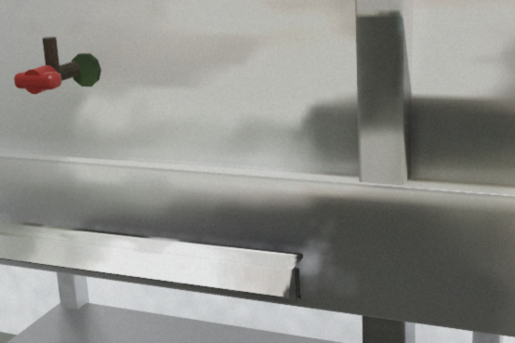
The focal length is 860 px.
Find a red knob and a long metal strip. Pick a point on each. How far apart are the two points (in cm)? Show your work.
Red knob: at (30, 81), depth ≈ 74.5 cm
Long metal strip: at (254, 268), depth ≈ 71.2 cm
Difference across the image ≈ 24.9 cm
Depth difference = 74.5 − 71.2 = 3.3 cm
Total distance = √(difference across the image² + depth difference²) = √(24.9² + 3.3²) = 25.1 cm
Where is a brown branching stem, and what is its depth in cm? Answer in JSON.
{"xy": [72, 68], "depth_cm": 78.7}
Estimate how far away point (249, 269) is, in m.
0.714
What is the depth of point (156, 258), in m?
0.751
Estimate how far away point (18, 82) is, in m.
0.750
